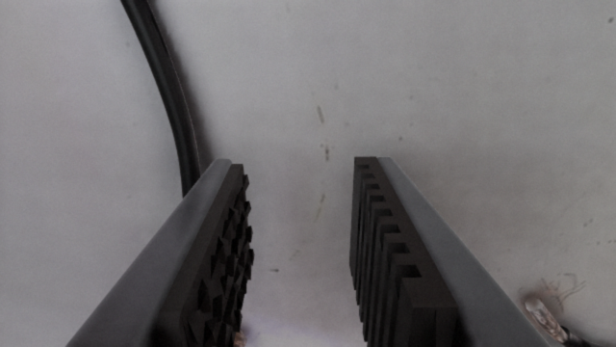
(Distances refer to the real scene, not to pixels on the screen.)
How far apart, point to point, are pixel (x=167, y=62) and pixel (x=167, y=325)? 64 mm.
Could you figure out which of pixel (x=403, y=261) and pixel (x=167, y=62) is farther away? Pixel (x=167, y=62).
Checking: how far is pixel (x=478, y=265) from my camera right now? 37 mm.
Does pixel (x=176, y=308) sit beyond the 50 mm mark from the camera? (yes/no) No.
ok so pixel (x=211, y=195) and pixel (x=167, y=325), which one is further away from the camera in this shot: Pixel (x=211, y=195).
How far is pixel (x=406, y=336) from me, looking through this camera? 34 mm.
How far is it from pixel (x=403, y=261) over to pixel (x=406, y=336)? 7 mm.
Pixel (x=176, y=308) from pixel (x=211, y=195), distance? 22 mm.
